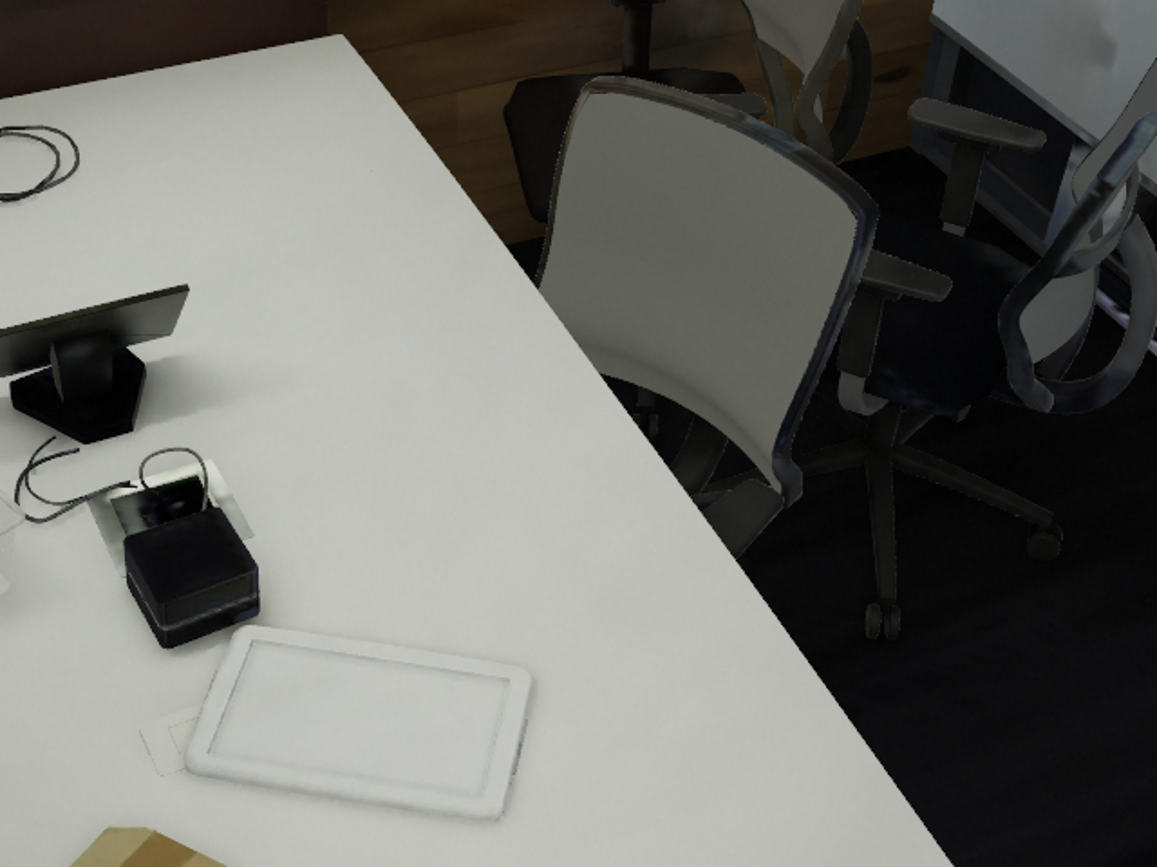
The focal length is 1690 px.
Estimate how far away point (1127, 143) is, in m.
2.291
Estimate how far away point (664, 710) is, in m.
1.819
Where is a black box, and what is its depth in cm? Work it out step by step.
Pixel: (188, 566)
Endpoints: (133, 598), (251, 554)
Span in pixels = sqrt((251 - 133)^2 + (598 - 554)^2) = 126 px
Real span: about 14.3 cm
Distance from the camera = focal length * real span / span in pixels = 1690 * 14.3 / 126 = 191.8 cm
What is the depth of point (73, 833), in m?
1.664
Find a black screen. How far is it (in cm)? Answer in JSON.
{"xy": [82, 372], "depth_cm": 207.6}
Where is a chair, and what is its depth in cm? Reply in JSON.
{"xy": [754, 257], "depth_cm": 225.5}
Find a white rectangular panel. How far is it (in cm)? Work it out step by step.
Pixel: (348, 714)
Endpoints: (204, 697), (522, 747)
Span in pixels = sqrt((522 - 204)^2 + (747 - 697)^2) = 322 px
Real span: about 34.1 cm
Distance from the camera = focal length * real span / span in pixels = 1690 * 34.1 / 322 = 179.0 cm
